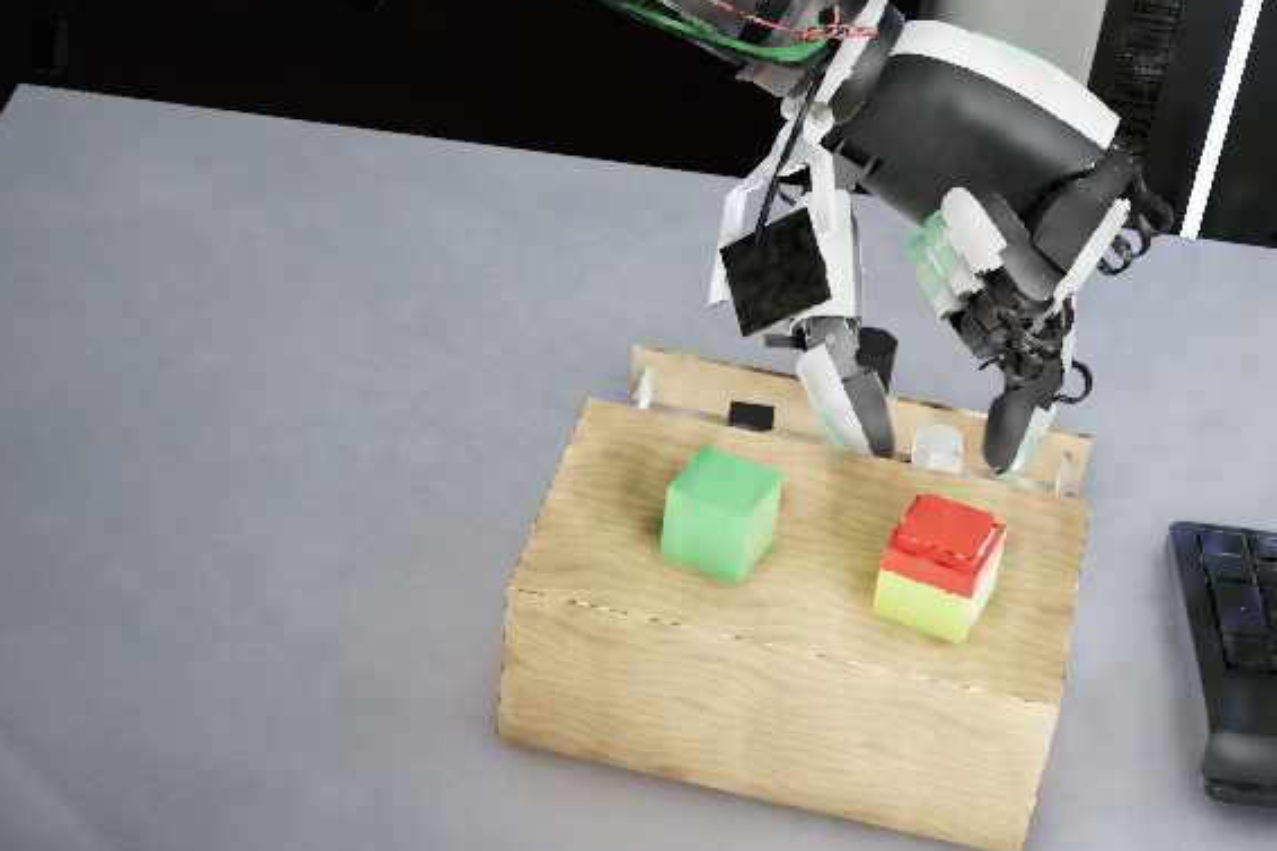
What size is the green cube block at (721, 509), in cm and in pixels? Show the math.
Real size: about 4.1 cm
Opposite edges: (697, 570), (742, 458)
Size in pixels = sqrt((742 - 697)^2 + (570 - 458)^2) = 121 px
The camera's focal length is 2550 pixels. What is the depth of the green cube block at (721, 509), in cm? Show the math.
Distance = focal length * real size / size in pixels = 2550 * 4.1 / 121 = 86.4 cm
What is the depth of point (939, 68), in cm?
90.1
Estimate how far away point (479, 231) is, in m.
1.138
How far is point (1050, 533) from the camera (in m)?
0.886
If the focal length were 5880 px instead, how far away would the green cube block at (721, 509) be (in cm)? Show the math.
Distance = focal length * real size / size in pixels = 5880 * 4.1 / 121 = 199.2 cm
